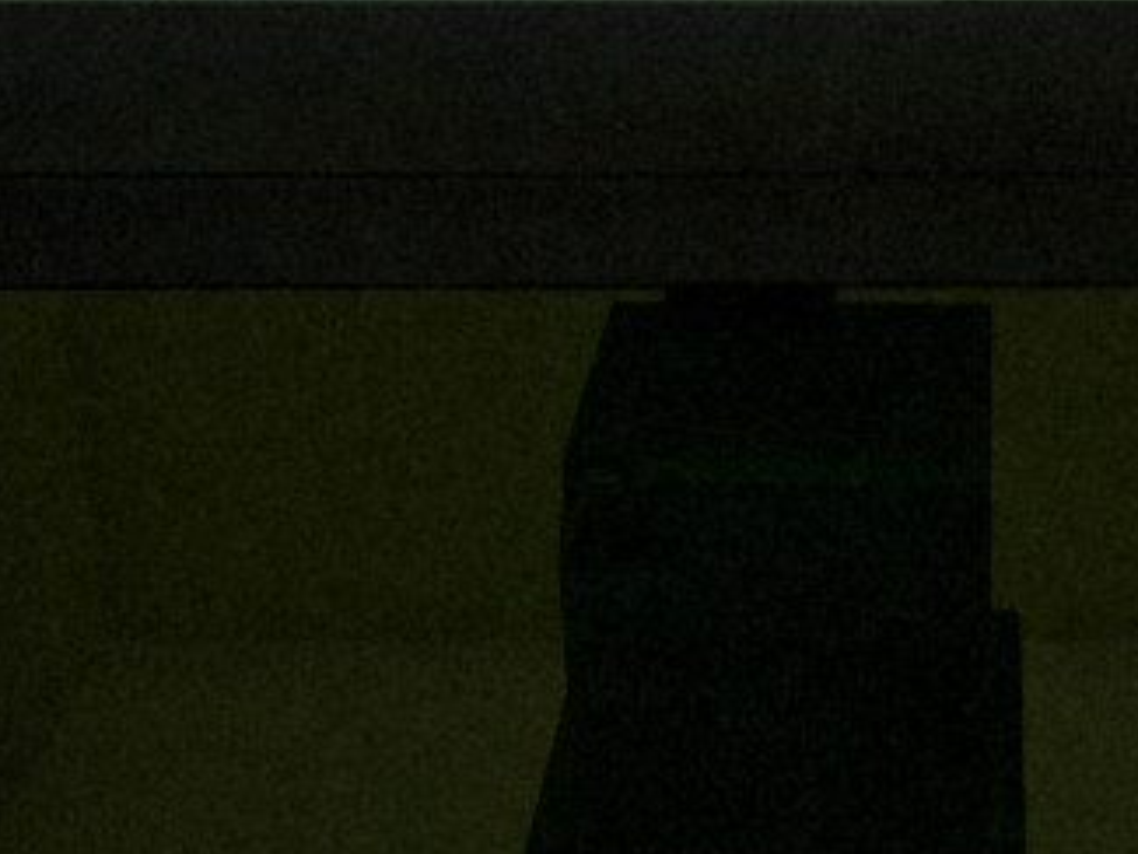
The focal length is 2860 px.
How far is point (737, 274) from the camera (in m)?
0.282
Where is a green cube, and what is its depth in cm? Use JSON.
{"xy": [716, 614], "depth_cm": 31.7}
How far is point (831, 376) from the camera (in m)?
0.337
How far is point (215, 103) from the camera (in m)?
0.274
